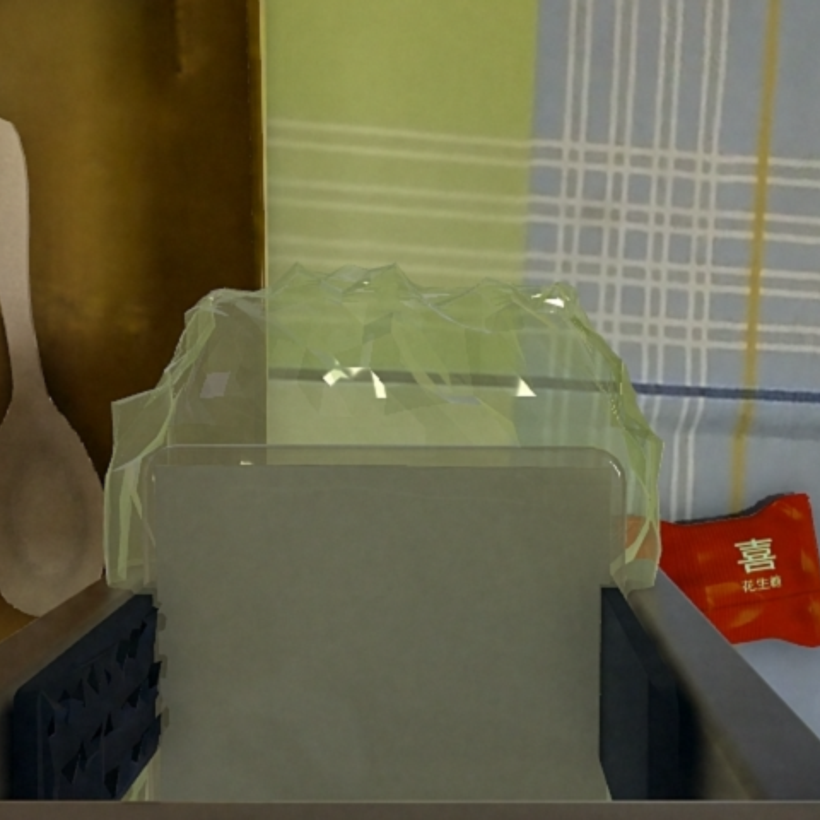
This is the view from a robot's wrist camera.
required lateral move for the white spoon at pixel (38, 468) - left
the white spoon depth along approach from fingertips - 0.180 metres
